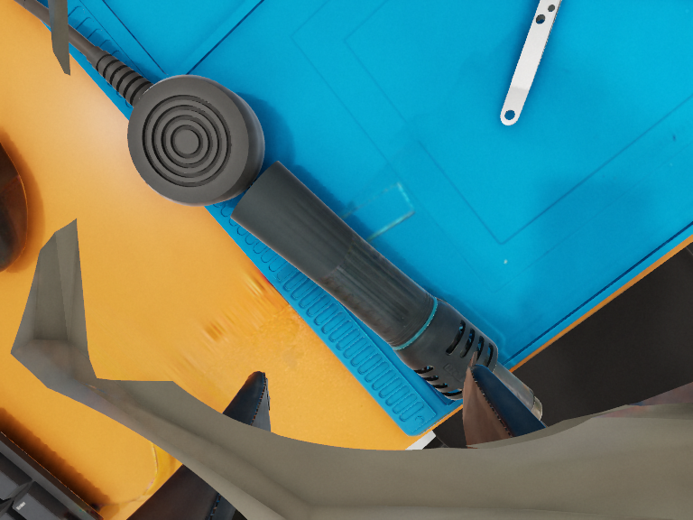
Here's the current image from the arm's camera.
In this picture, how far from the camera is the silver perforated tweezers at 518,95?
Options: 45.3 centimeters | 21.2 centimeters
Answer: 21.2 centimeters
Tell me the distance from the viewpoint to point 594,147.
Options: 13.2 centimeters | 22.2 centimeters | 63.1 centimeters | 37.5 centimeters
Answer: 22.2 centimeters
distance camera point 180,15
Options: 21.0 centimeters | 2.9 centimeters | 10.9 centimeters | 5.6 centimeters
Answer: 21.0 centimeters
i need the depth for point 580,285
Options: 23.8 centimeters | 104.2 centimeters | 49.8 centimeters
Answer: 23.8 centimeters
Does the camera see point 487,68 from a shorter distance than point 82,446?
Options: No | Yes
Answer: Yes
